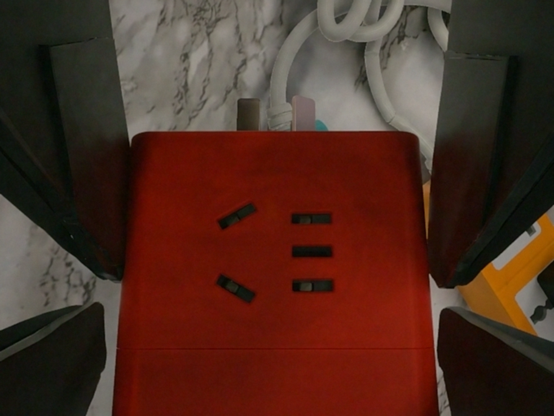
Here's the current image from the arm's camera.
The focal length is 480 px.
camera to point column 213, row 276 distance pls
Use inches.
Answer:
3.5in.
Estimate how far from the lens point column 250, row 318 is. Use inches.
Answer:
3.4in.
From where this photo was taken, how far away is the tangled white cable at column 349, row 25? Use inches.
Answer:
7.7in.
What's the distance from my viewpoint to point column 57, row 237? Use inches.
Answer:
3.1in.
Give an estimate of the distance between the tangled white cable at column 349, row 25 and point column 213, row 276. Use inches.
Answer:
5.6in.
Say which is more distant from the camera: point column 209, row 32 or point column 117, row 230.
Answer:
Point column 209, row 32.
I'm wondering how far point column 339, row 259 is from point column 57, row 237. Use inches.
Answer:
1.9in.
